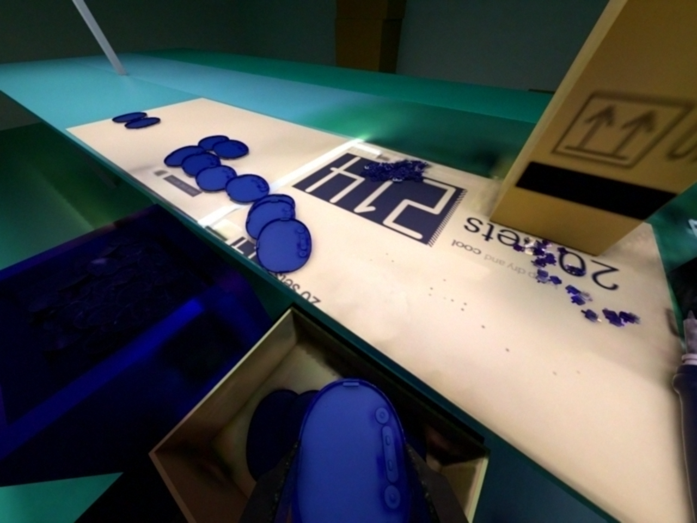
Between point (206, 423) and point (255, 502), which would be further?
point (206, 423)

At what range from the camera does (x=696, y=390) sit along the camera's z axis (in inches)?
6.11

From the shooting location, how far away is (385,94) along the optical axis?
778 millimetres

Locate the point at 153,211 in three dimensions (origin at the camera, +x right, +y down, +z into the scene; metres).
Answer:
(-0.758, -0.196, 0.834)

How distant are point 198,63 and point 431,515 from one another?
6.249 ft

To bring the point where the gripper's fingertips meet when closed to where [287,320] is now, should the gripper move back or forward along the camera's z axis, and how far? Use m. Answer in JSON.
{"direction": "forward", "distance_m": 0.122}

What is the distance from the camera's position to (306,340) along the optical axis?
0.302 meters

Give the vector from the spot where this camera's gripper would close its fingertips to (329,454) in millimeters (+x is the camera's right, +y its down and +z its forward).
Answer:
(-14, -1, -10)

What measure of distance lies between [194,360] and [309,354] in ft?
1.746

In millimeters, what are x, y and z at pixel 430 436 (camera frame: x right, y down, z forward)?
(90, 191, 235)

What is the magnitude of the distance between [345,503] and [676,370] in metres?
0.274

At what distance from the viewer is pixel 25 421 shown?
407 millimetres

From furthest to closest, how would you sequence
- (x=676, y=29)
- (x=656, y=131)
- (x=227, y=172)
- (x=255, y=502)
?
(x=227, y=172), (x=656, y=131), (x=676, y=29), (x=255, y=502)

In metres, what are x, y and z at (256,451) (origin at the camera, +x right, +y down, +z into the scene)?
(-0.096, 0.198, 0.222)

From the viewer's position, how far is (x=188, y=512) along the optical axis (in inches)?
6.04

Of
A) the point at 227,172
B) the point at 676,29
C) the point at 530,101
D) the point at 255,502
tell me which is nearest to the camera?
the point at 255,502

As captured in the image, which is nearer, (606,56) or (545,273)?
(606,56)

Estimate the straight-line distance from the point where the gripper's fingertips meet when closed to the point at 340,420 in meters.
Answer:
0.015

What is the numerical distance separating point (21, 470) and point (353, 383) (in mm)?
739

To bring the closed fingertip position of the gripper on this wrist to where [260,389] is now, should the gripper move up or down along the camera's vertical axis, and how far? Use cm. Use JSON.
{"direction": "down", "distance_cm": 4.2}

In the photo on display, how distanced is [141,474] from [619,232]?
1.239 m

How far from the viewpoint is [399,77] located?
0.984m

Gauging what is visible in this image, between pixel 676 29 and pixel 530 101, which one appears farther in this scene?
pixel 530 101

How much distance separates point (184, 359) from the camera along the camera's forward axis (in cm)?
58.6

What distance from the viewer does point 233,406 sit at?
23.8 cm

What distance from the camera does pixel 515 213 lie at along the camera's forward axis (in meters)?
0.278

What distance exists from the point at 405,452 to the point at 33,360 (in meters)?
0.962
